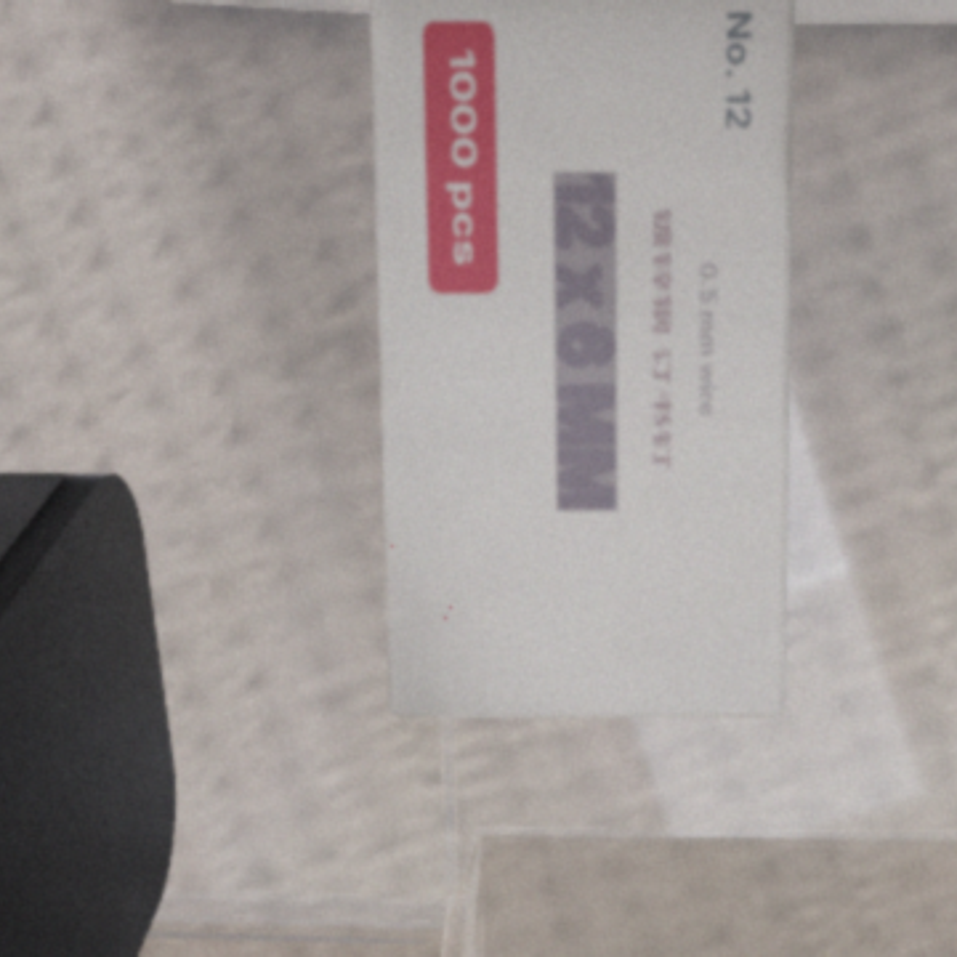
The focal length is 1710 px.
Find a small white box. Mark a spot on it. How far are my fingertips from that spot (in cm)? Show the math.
Where the fingertips would meet: at (615, 713), depth ≈ 7.6 cm
Small white box: at (559, 538), depth ≈ 12.7 cm
Forward = object depth − fingertip depth = 12.7 − 7.6 = 5.1 cm
Right of the fingertips ≈ -0.5 cm
Down from the fingertips ≈ -0.6 cm
Distance = √(forward² + right² + down²) = √(5.1² + (-0.5)² + (-0.6)²) = 5.2 cm
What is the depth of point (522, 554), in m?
0.127
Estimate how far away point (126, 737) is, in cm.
7.6
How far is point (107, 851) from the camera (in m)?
0.073
